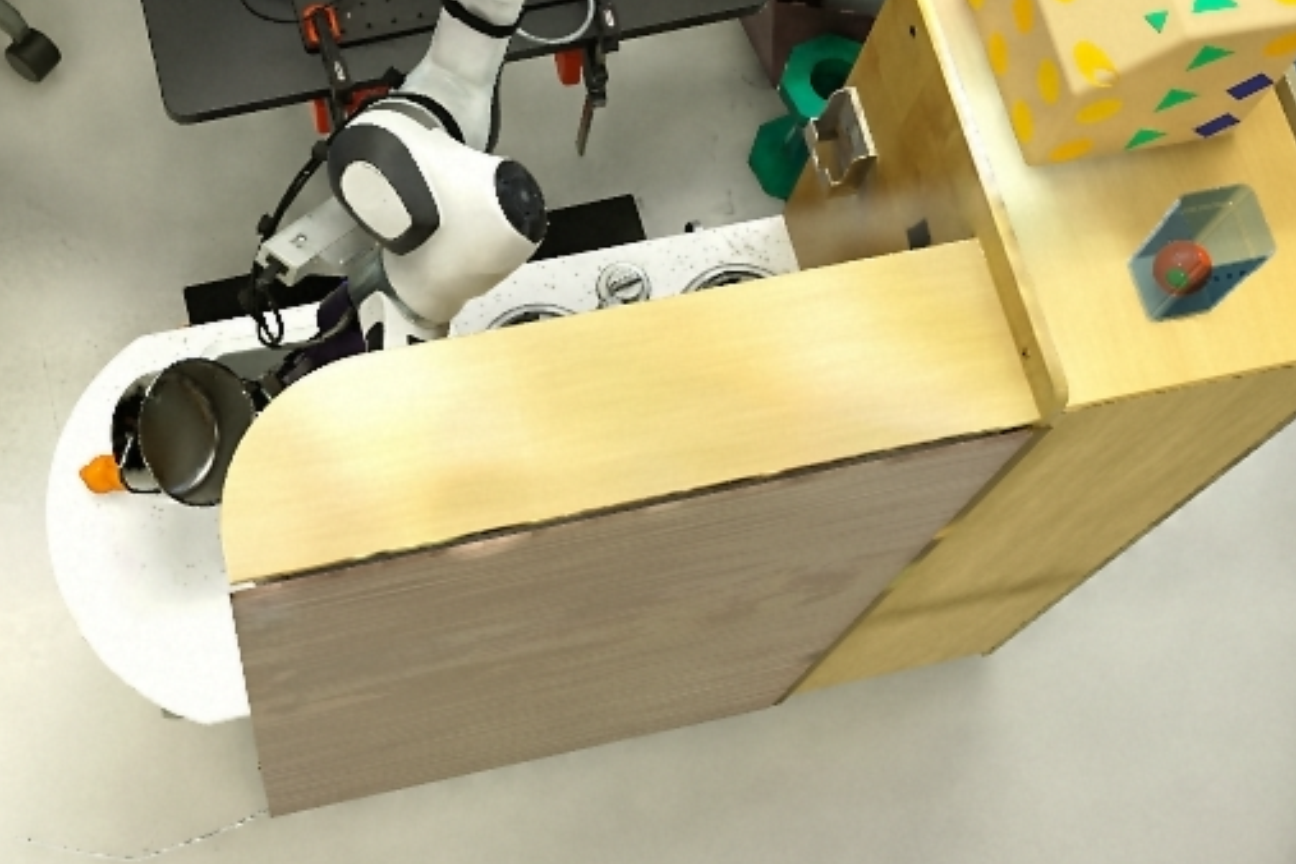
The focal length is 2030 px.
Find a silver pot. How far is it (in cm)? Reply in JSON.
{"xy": [182, 430], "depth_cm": 183.1}
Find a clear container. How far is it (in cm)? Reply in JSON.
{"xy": [1241, 226], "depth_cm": 148.4}
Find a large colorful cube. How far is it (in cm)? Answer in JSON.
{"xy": [1143, 19], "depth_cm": 144.3}
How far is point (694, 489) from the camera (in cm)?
149.0
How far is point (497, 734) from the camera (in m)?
2.193
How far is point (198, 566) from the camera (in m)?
1.878
